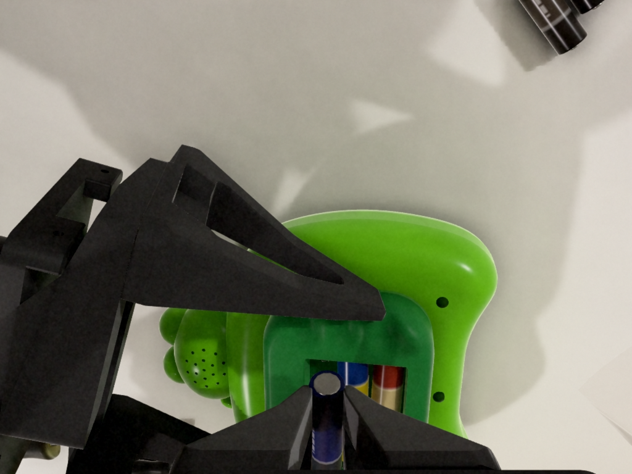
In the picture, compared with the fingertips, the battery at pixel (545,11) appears higher.
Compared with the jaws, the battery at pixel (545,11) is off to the right.
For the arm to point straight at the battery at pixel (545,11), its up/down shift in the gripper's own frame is 11.4 cm up.
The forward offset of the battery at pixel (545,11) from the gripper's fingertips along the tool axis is 4.2 cm.
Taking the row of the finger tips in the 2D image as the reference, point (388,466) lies below it.
